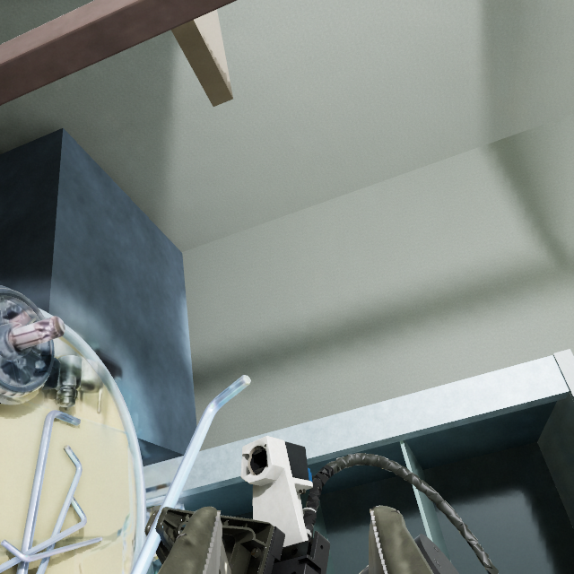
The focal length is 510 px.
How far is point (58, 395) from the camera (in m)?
0.588
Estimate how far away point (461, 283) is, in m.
1.450
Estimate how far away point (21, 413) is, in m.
0.542
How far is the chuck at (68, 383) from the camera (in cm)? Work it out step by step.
Real span: about 6.0 cm
Endpoints: (67, 407), (70, 355)
Span in pixels = sqrt((70 - 67)^2 + (407 - 355)^2) = 52 px
Depth = focal length * real span / span in pixels = 510 * 6.0 / 52 = 58.8 cm
